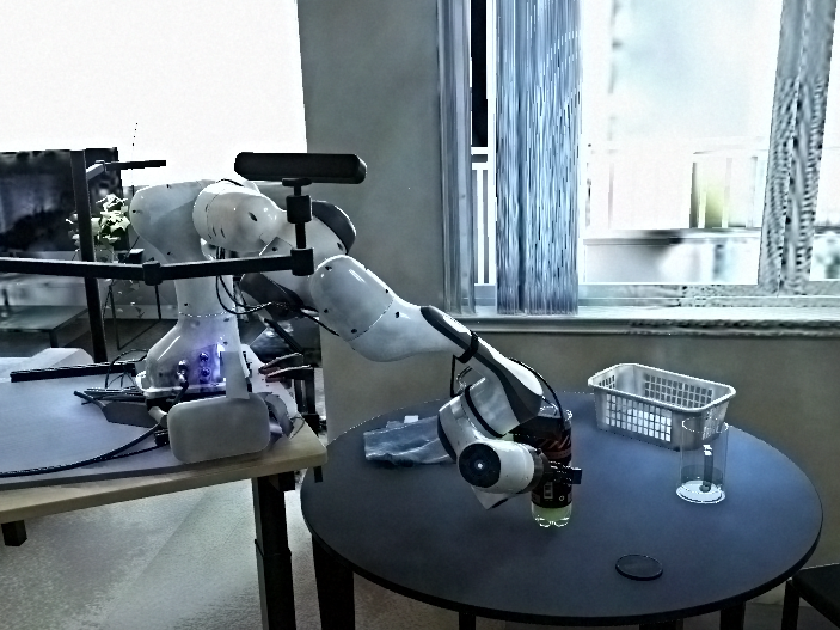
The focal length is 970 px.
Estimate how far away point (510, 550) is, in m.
1.800
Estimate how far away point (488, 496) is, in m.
1.671
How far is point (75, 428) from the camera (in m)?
1.827
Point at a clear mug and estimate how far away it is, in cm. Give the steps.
Pixel: (700, 470)
Edges: (700, 503), (704, 417)
Size in pixels = sqrt((704 - 700)^2 + (503 - 417)^2) = 86 px
True size: about 17.2 cm
Distance = focal length * true size / size in pixels = 970 * 17.2 / 86 = 194.0 cm
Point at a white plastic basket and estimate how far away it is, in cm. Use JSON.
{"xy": [624, 416], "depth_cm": 235.1}
